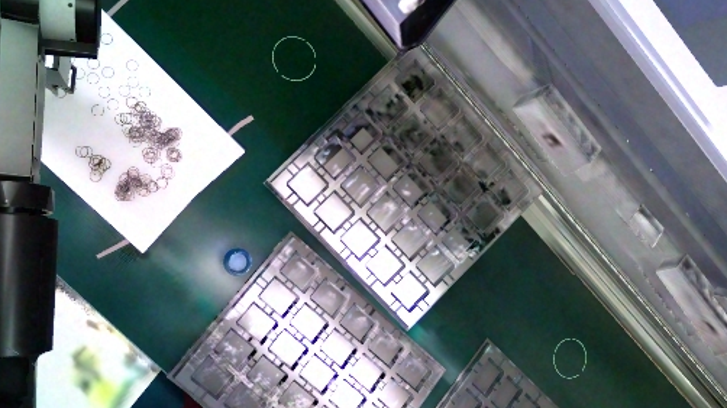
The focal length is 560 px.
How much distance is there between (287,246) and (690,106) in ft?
1.91

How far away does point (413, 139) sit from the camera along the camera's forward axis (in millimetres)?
944

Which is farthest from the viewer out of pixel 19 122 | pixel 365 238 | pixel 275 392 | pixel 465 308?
pixel 465 308

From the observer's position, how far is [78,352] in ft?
3.64

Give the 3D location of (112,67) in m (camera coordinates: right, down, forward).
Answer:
(-0.383, -0.209, 0.828)

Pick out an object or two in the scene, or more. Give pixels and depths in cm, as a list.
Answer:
- white paper sheet (151,219): 83.8 cm
- clear plastic blister tray (255,362): 86.6 cm

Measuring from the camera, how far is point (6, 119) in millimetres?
422

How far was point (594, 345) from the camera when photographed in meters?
1.12

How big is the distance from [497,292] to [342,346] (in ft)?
1.04

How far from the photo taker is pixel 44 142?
0.79 metres

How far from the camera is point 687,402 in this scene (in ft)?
3.93

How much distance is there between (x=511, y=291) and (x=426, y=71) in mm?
439

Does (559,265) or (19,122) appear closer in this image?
(19,122)

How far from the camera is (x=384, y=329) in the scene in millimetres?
942

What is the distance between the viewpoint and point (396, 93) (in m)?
0.93

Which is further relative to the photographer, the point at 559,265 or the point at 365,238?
the point at 559,265

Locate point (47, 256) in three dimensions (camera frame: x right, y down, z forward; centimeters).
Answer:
(-24.4, 4.1, 41.7)

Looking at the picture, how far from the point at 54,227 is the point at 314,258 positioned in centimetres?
51.2
